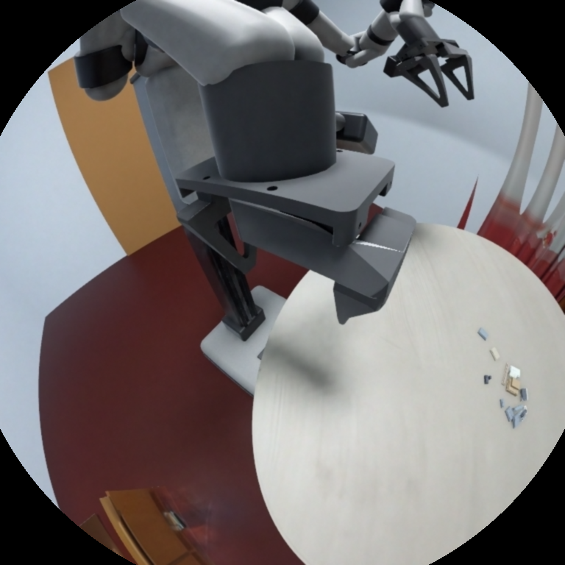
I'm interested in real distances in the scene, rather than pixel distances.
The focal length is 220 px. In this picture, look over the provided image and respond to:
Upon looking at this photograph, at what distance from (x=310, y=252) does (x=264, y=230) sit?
0.070 feet

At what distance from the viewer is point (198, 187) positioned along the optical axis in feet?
0.305

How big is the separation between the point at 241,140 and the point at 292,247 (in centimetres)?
4.5

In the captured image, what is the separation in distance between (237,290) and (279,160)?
0.721 metres

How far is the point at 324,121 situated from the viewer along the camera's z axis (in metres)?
0.065

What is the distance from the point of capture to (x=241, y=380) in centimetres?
84.9

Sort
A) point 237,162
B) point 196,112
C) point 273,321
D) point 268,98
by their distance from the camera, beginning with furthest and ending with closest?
1. point 273,321
2. point 196,112
3. point 237,162
4. point 268,98

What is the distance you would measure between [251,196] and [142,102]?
20.36 inches

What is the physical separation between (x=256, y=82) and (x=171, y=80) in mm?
324

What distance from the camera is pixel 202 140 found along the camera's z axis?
0.302 metres

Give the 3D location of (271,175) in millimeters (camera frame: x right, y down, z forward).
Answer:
(-4, -40, 75)

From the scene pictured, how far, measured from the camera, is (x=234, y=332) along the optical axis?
0.954m

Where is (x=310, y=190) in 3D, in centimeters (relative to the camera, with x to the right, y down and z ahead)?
(0.9, -3.1, 6.8)

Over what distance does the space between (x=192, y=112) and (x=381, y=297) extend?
1.249 feet

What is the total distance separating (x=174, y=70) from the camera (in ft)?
0.619

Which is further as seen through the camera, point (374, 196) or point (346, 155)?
point (346, 155)

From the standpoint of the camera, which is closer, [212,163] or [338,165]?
[338,165]

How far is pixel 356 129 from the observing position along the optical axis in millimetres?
115

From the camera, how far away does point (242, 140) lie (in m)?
0.065

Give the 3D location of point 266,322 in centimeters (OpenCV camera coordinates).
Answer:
(-7.4, 18.9, 101.9)

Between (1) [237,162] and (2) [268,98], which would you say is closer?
(2) [268,98]

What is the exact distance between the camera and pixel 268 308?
1071 millimetres

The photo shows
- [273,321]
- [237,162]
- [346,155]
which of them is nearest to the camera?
[237,162]
